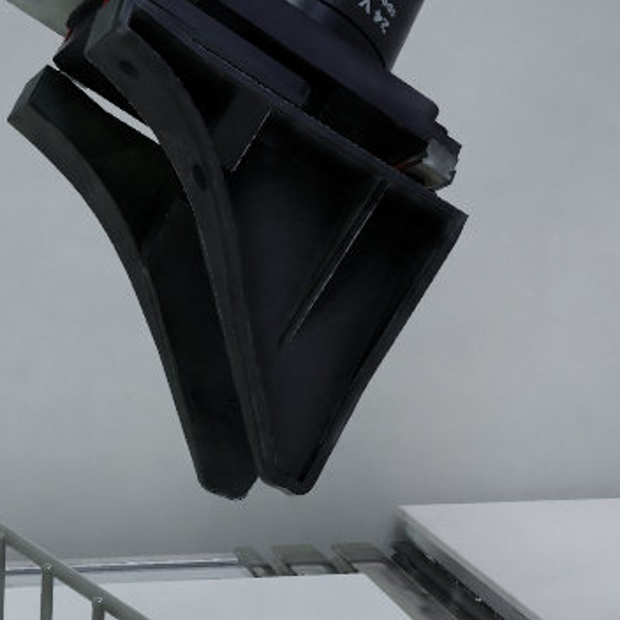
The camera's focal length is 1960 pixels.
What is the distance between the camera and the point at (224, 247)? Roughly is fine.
around 47 cm
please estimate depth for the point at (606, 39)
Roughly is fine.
around 94 cm
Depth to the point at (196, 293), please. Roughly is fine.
around 52 cm
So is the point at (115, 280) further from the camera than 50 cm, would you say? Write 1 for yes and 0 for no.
1
